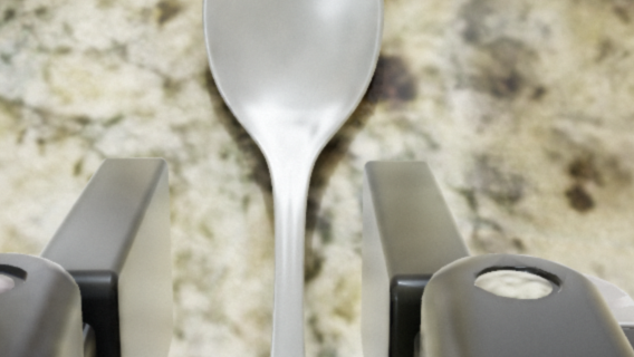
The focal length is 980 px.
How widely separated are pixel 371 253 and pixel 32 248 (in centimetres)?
9.7

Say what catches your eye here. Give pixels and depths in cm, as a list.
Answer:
- metal spoon [276, 32]: 18.2 cm

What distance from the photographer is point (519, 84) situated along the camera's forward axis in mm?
183

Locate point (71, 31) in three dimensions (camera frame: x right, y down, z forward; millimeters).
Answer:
(-47, -28, 184)

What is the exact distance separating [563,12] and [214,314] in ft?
0.286

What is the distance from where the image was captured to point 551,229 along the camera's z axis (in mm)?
176

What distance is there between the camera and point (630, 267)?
17.4cm

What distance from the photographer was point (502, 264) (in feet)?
0.217

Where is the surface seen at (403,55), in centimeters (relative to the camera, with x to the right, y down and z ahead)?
(1.6, -2.3, 18.4)

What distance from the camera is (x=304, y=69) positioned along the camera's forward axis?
181mm

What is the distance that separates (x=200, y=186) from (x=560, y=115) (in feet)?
0.223

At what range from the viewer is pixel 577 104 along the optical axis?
7.18 inches

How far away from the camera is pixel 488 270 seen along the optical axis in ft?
0.216

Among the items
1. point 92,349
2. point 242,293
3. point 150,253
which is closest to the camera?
point 92,349

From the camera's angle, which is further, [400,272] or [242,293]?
[242,293]

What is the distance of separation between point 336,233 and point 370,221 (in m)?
0.079

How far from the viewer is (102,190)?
0.307 ft

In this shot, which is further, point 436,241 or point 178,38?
point 178,38
